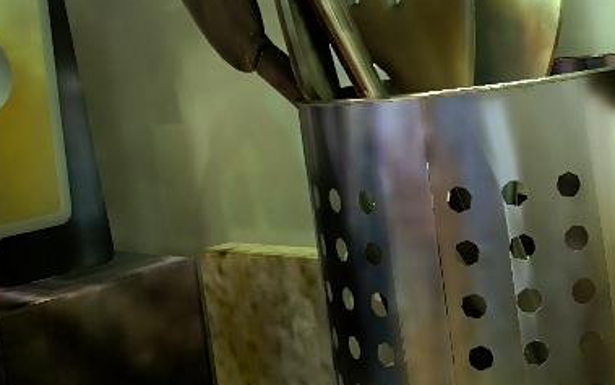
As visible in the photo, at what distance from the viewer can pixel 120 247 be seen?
0.768 m

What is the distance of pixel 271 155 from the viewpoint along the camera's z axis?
631 mm

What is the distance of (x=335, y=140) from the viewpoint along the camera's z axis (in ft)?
1.202

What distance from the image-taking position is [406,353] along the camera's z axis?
359 mm

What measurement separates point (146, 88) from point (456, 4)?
31.1cm

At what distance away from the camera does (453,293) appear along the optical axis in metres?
0.348

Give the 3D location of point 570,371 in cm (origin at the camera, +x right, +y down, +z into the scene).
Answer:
(7.3, 5.0, 34.7)

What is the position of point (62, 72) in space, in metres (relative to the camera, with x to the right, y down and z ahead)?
(-0.119, -0.058, 0.611)

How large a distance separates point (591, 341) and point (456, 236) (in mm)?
133

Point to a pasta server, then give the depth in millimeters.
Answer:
[208,0], 428 millimeters

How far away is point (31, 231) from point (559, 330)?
328 mm

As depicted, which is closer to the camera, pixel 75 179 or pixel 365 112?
pixel 365 112

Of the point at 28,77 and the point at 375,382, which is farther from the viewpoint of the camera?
the point at 28,77

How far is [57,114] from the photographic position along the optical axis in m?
0.609

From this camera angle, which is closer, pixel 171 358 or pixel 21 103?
pixel 21 103

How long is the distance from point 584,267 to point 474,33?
12.0 centimetres

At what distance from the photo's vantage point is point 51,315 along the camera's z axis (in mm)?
610

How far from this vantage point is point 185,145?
27.21 inches
